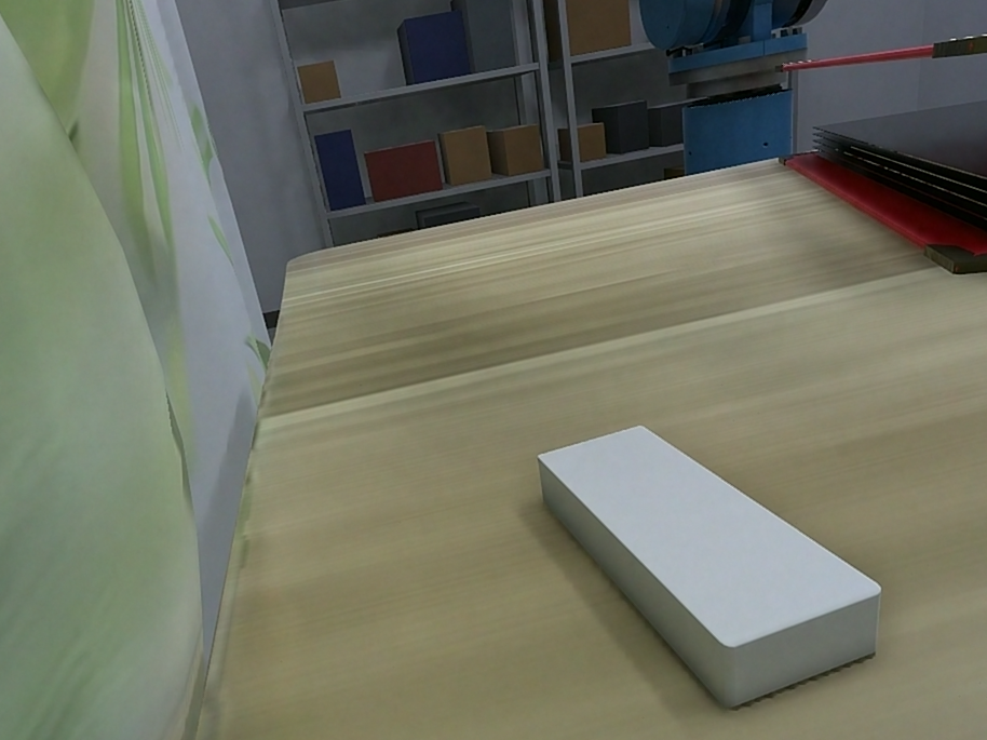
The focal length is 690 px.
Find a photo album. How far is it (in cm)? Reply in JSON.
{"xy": [929, 199], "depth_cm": 27.6}
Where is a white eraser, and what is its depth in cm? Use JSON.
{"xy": [695, 592], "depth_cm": 8.4}
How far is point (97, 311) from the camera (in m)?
0.076
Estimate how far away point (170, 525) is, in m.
0.090
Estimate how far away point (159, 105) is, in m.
0.358
